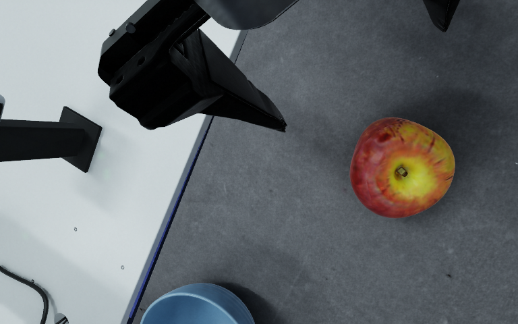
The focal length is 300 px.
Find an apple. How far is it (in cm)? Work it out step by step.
Location: (391, 154)
Edge pixels: (385, 217), (417, 123)
Span in the image = sqrt((417 - 385)**2 + (217 - 123)**2) = 99 px
True span ~ 6.8 cm
Distance = focal length * true span / span in the image = 300 * 6.8 / 99 = 20.6 cm
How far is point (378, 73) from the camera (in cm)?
24.8
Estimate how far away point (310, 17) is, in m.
0.259
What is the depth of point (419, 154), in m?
0.192
